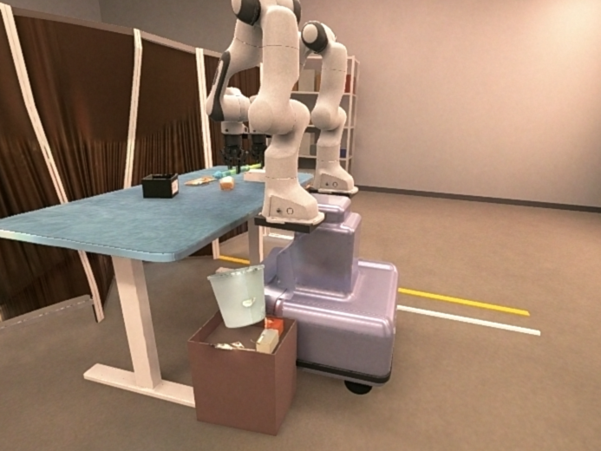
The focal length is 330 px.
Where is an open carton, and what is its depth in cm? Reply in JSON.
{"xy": [225, 352], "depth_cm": 108.2}
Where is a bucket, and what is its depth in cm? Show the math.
Pixel: (234, 284)
Endpoints: (217, 302), (264, 292)
Apparent size = √((264 − 217)² + (302 − 292)²) = 48 px
True size ≈ 16.3 cm
Distance = focal length × true size / apparent size = 330 × 16.3 / 48 = 112.1 cm
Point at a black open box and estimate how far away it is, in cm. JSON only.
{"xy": [171, 190], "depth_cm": 137.3}
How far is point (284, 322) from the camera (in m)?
1.246
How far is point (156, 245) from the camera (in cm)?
91.7
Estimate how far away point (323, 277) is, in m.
1.357
